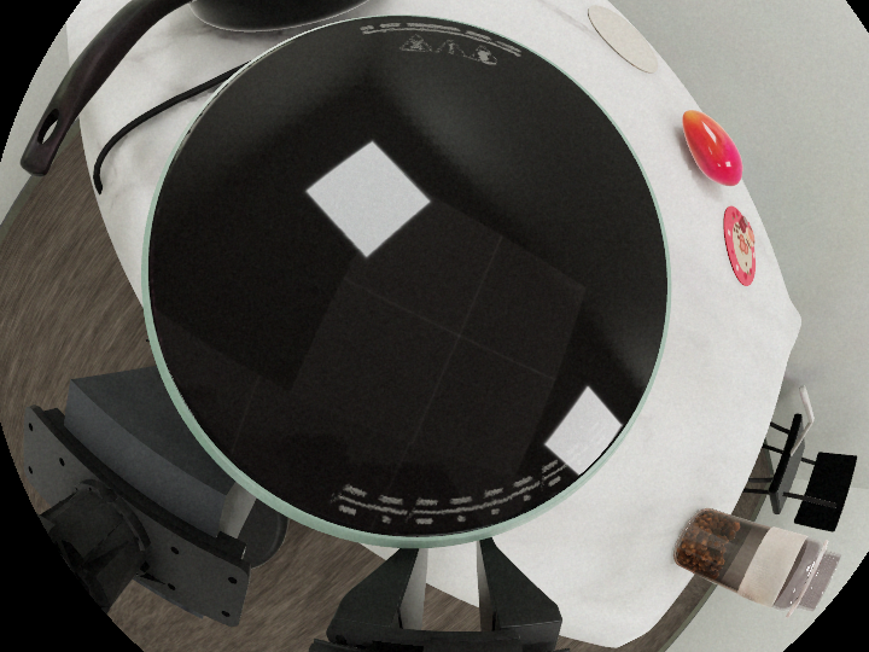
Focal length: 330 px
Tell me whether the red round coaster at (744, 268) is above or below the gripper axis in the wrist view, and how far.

17.0 centimeters up

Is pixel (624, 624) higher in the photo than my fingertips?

No

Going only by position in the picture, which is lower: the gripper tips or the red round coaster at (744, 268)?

The gripper tips

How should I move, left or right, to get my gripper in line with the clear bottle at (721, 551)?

Right

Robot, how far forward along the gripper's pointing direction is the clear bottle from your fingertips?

Around 6.6 centimeters

